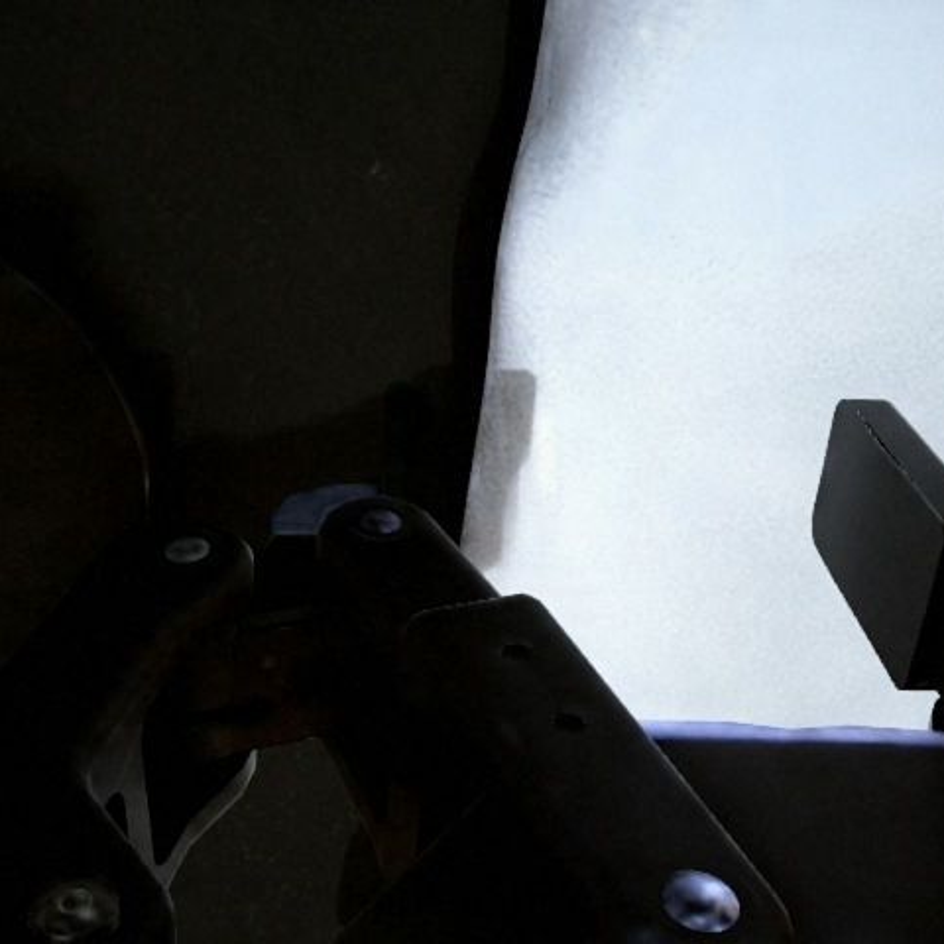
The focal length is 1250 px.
tool-frame move to pixel column 146, row 117 = 7.8 cm left, then 2.8 cm up, then 7.7 cm forward
pixel column 368, row 262 left-right offset from the jaws = 3.8 cm left
pixel column 368, row 262 depth estimate = 24.2 cm
